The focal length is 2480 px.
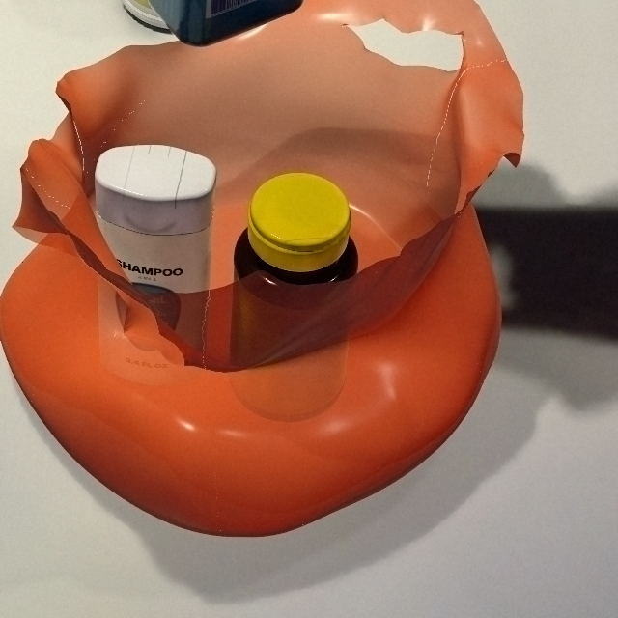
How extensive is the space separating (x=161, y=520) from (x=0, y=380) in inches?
3.88

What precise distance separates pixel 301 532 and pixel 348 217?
132 millimetres

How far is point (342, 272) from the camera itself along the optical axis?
97.7 cm

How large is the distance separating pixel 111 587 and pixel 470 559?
14.4cm

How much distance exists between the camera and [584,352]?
106.9 centimetres

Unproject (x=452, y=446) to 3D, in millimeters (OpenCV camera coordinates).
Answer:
(60, 57, 1032)

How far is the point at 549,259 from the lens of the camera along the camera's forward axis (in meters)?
1.104

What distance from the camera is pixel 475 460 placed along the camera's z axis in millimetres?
1028

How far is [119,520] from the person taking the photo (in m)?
0.998

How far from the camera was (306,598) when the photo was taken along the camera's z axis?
38.54 inches

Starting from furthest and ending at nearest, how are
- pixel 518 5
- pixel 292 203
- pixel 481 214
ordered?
pixel 518 5
pixel 481 214
pixel 292 203

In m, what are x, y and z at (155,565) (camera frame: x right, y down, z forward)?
(-0.061, 0.102, 0.985)

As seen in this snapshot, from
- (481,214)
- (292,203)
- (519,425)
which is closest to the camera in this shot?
(292,203)

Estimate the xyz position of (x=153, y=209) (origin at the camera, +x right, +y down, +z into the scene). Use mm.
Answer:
(-60, -39, 955)

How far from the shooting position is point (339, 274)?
0.976 metres

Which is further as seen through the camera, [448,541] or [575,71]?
[575,71]

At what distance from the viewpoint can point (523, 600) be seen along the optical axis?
984mm

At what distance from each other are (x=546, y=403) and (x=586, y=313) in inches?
2.17

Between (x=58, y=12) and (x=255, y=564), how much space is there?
0.331m

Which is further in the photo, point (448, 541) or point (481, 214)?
point (481, 214)

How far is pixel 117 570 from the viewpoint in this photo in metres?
0.982

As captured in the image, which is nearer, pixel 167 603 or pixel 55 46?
pixel 167 603

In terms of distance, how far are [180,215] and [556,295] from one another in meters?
0.208
